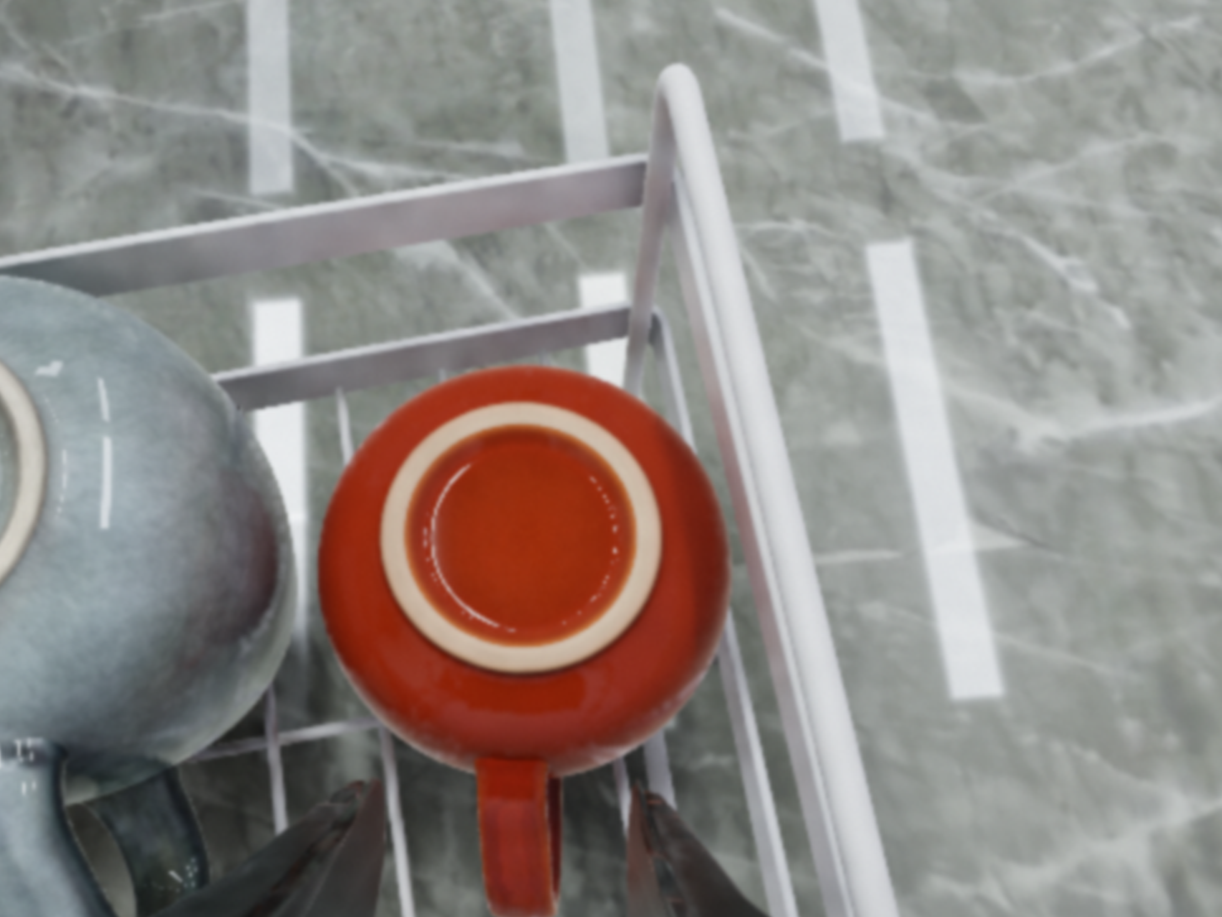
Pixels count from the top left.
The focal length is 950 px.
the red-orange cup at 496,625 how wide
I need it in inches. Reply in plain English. The physical width of the red-orange cup at 496,625 comes out to 2.9 in.
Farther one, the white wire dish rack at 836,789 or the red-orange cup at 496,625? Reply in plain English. Comparing how far the white wire dish rack at 836,789 and the red-orange cup at 496,625 are from the camera, the farther is the red-orange cup.
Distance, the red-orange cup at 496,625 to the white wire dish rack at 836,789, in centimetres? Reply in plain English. Measured in 3D, the distance from the red-orange cup at 496,625 to the white wire dish rack at 836,789 is 6.9 cm.
